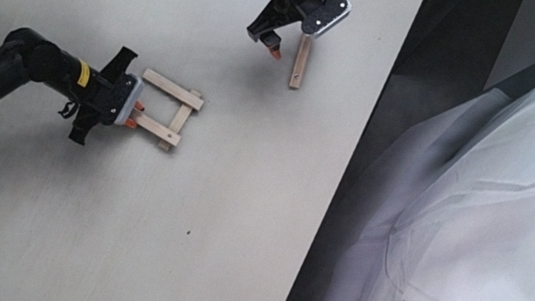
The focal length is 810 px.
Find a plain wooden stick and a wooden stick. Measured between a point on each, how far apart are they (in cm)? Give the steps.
Plain wooden stick: at (195, 103), depth: about 133.8 cm
Wooden stick: at (173, 136), depth: about 131.9 cm
Difference across the image: about 6.6 cm
Depth difference = 133.8 - 131.9 = 1.9 cm
Straight-line distance = sqrt(difference across the image^2 + depth difference^2) = sqrt(6.6^2 + 1.9^2) = 6.9 cm
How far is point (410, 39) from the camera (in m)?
2.141
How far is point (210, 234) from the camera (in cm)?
135.1
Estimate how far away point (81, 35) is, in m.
1.334
